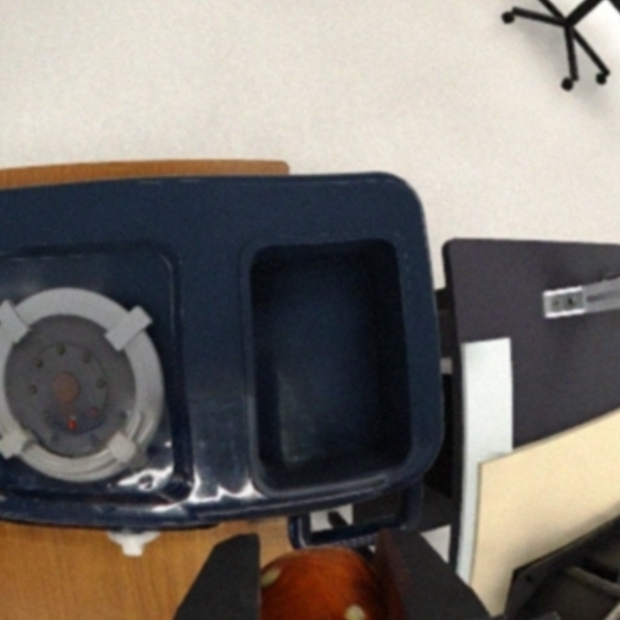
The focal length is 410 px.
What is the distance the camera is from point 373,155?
1.009 meters

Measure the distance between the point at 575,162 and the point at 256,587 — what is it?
165.0 centimetres

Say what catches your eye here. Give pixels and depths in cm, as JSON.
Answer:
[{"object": "dark blue toy stove", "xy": [74, 405], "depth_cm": 14.5}]

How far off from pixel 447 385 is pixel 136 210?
0.434 metres

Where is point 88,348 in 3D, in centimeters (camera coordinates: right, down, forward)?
(-9.1, 1.8, 15.0)

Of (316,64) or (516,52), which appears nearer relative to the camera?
(316,64)

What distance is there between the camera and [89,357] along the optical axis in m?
0.148

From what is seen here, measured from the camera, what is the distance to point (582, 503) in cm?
26.1

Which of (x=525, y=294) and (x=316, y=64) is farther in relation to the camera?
(x=316, y=64)

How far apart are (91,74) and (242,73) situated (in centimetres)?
41.5

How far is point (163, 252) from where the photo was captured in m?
0.165

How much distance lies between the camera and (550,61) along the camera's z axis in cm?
129.0

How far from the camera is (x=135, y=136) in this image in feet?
2.812

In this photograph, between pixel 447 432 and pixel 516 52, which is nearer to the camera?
pixel 447 432

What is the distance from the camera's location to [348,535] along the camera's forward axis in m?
0.177

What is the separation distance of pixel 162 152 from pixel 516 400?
902 millimetres

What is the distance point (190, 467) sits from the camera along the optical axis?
157 mm

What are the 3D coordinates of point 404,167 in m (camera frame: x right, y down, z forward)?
(0.258, -0.378, 1.028)
